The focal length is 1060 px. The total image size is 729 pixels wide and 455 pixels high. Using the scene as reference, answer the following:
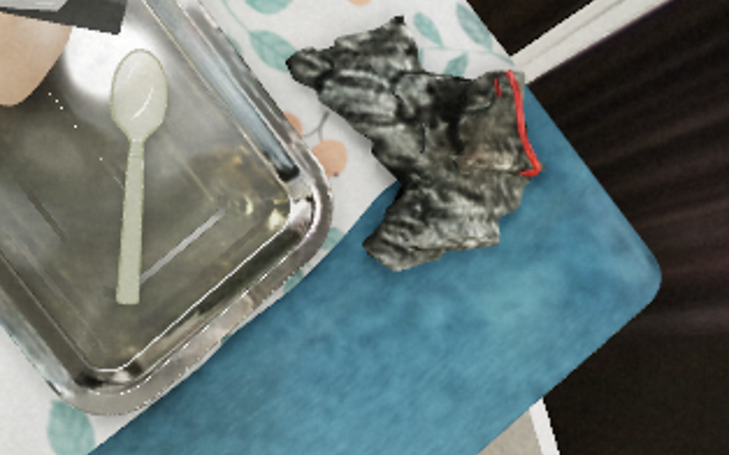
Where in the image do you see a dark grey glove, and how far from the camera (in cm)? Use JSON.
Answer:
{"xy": [486, 161], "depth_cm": 61.2}

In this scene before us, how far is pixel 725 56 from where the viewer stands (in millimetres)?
864

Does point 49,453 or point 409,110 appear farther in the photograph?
point 409,110

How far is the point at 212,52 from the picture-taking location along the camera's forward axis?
586mm

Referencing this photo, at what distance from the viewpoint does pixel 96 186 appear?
0.572 metres

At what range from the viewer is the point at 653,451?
3.698 ft

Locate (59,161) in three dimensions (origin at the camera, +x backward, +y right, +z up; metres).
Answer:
(-0.568, -0.164, 0.036)

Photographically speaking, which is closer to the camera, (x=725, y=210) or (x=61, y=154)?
(x=61, y=154)

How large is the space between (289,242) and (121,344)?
10.7cm

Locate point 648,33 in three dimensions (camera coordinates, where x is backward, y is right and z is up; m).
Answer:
(-0.950, 0.250, 0.170)

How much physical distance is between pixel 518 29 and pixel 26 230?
2.266 feet

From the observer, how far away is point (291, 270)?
0.582 m

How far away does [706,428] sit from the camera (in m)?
1.024

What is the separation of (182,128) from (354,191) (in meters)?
0.104

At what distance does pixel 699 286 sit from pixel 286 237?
0.519 metres

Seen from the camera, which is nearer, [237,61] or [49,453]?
[49,453]

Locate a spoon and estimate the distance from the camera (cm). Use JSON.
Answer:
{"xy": [138, 84], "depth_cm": 58.3}

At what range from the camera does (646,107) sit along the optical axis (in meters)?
0.981

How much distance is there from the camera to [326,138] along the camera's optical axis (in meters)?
0.614
